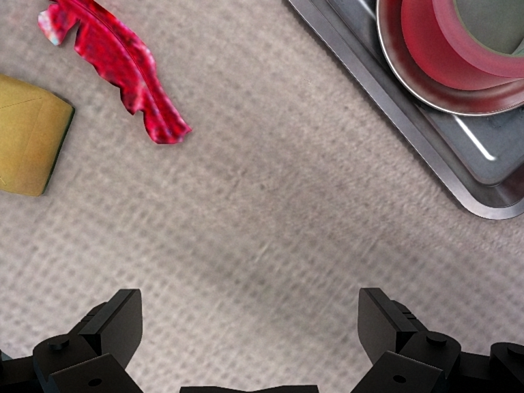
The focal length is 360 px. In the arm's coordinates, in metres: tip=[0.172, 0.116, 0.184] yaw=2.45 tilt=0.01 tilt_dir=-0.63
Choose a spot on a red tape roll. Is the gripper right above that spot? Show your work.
Red tape roll: pixel (480, 69)
Spot straight below the gripper: (254, 234)
Offset right in the image: about 0.130 m
Offset up in the image: about 0.108 m
Image right, in the arm's axes = (cos(yaw), sin(yaw)) = (cos(2.45), sin(2.45)) = (-0.770, 0.638)
Image up, in the arm's axes = (-sin(yaw), cos(yaw)) = (-0.638, -0.770)
Move = offset right * image right + offset up * image up = 0.130 * (-0.770, 0.638) + 0.108 * (-0.638, -0.770) = (-0.169, 0.000) m
Target = tip + move = (0.172, 0.116) + (-0.169, 0.000) = (0.003, 0.116) m
Distance to move = sqrt((-0.169)^2 + 0.000^2) = 0.169 m
Lined up (within 0.02 m)? 0.169 >= 0.02, so no
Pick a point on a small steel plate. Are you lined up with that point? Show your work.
Small steel plate: pixel (429, 90)
Spot straight below the gripper: (254, 234)
Offset right in the image: about 0.121 m
Offset up in the image: about 0.103 m
Image right, in the arm's axes = (cos(yaw), sin(yaw)) = (cos(2.45), sin(2.45)) = (-0.770, 0.638)
Image up, in the arm's axes = (-sin(yaw), cos(yaw)) = (-0.638, -0.770)
Move = offset right * image right + offset up * image up = 0.121 * (-0.770, 0.638) + 0.103 * (-0.638, -0.770) = (-0.159, -0.002) m
Target = tip + move = (0.172, 0.116) + (-0.159, -0.002) = (0.013, 0.114) m
Distance to move = sqrt((-0.159)^2 + (-0.002)^2) = 0.159 m
Lined up (within 0.02 m)? 0.159 >= 0.02, so no
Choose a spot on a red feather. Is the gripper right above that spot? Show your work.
Red feather: pixel (95, 33)
Spot straight below the gripper: (254, 234)
Offset right in the image: about -0.106 m
Offset up in the image: about 0.141 m
Image right, in the arm's axes = (cos(yaw), sin(yaw)) = (cos(2.45), sin(2.45)) = (-0.770, 0.638)
Image up, in the arm's axes = (-sin(yaw), cos(yaw)) = (-0.638, -0.770)
Move = offset right * image right + offset up * image up = -0.106 * (-0.770, 0.638) + 0.141 * (-0.638, -0.770) = (-0.008, -0.176) m
Target = tip + move = (0.172, 0.116) + (-0.008, -0.176) = (0.164, -0.060) m
Distance to move = sqrt((-0.008)^2 + (-0.176)^2) = 0.176 m
Lined up (within 0.02 m)? 0.176 >= 0.02, so no
